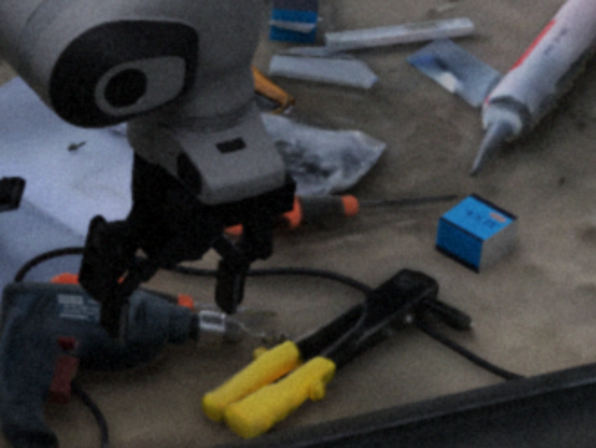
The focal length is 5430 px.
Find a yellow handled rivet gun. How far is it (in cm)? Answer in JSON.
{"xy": [235, 394], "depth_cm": 435.8}
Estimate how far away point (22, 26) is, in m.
3.738
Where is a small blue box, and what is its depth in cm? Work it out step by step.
Pixel: (486, 242)
Edges: (443, 215), (508, 252)
Apparent size = √((508 - 443)² + (252 - 215)²) = 75 px
True size ≈ 6.6 cm
Distance from the camera = focal length × true size / apparent size = 5430 × 6.6 / 75 = 477.8 cm
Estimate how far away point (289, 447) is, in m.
4.308
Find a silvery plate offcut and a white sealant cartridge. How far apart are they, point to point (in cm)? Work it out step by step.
Silvery plate offcut: at (311, 67), depth ≈ 476.5 cm
White sealant cartridge: at (510, 112), depth ≈ 467.2 cm
Gap in the image plane ≈ 17.6 cm
Depth gap = 476.5 - 467.2 = 9.3 cm
Total distance = √(gap in the image plane² + depth gap²) = √(17.6² + 9.3²) = 19.9 cm
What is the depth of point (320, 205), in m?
4.567
